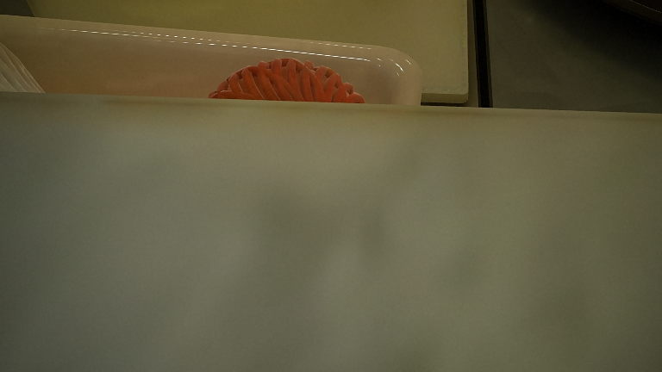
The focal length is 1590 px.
How far off is pixel 524,5 from whoever took this picture? Report lengths in metres. Answer in JSON. Answer: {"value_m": 0.999}
what depth is pixel 321,50 at
Report lengths in metres. Answer in JSON. Answer: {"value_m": 0.808}
How far is pixel 637,46 from me, looking through this camera? Report lengths in metres. Answer in JSON. Answer: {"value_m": 0.972}
I want to know how far pixel 637,46 is from pixel 382,10. Report lengths in metres. Answer in JSON. Answer: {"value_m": 0.158}
